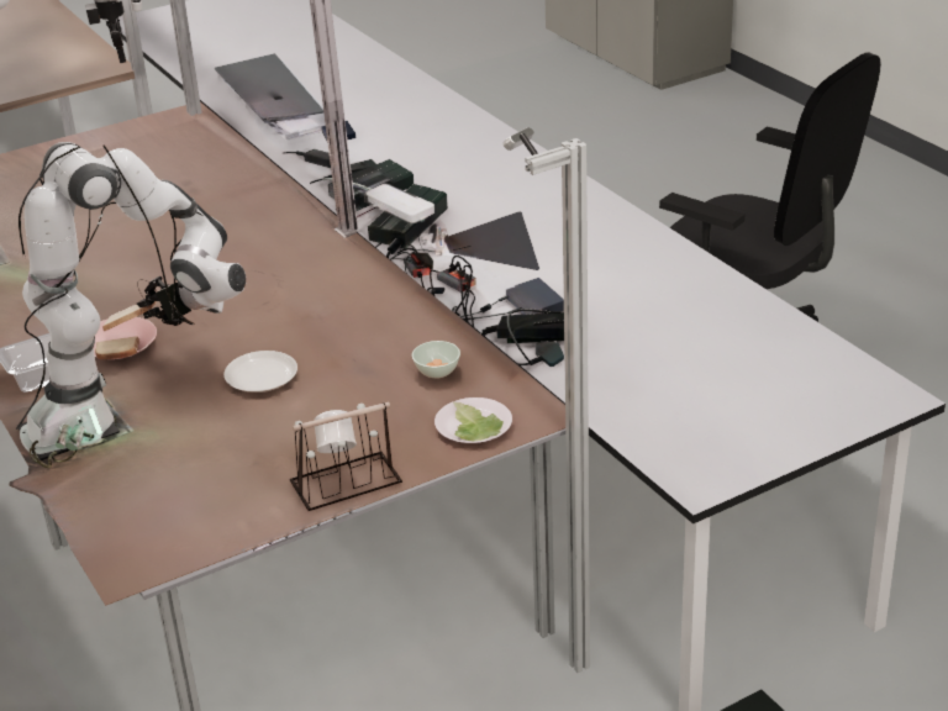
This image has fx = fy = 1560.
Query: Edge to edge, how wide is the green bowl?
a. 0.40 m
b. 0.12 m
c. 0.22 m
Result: b.
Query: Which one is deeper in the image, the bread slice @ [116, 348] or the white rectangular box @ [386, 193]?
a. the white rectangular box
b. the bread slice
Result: a.
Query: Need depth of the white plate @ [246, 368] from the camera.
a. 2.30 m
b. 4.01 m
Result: b.
